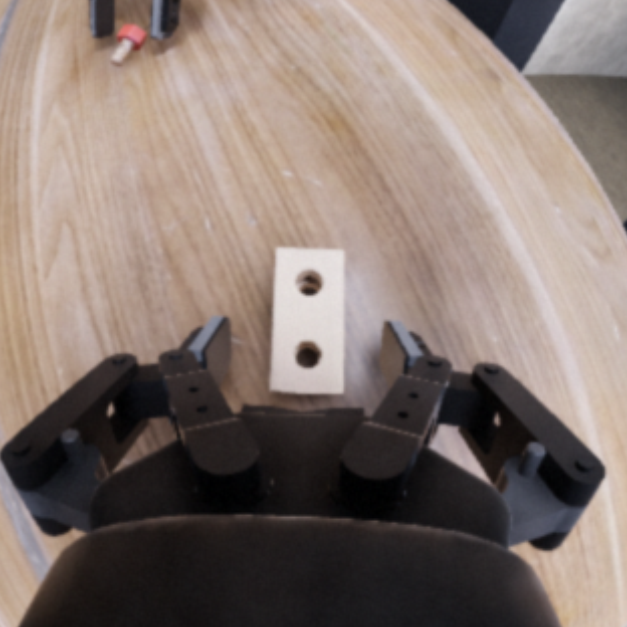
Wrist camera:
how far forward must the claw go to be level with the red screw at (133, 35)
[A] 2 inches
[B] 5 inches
[B] 5 inches

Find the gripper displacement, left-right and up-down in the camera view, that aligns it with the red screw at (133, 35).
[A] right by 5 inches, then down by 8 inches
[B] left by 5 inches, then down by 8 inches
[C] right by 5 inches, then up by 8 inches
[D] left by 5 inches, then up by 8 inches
[D] left by 5 inches, then up by 8 inches

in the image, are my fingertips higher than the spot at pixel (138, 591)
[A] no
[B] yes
[B] yes

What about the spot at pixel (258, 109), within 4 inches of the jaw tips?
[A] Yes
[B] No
[B] No

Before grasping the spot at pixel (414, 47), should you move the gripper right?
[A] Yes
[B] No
[A] Yes

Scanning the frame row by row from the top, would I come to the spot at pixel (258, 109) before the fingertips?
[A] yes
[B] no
[A] yes

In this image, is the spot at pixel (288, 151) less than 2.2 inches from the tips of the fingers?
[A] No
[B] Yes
[A] No

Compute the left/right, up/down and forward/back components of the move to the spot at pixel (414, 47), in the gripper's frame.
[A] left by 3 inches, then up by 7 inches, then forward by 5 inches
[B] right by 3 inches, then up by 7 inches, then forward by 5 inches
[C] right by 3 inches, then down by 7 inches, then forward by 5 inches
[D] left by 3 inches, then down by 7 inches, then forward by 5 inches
[B] right by 3 inches, then up by 7 inches, then forward by 5 inches

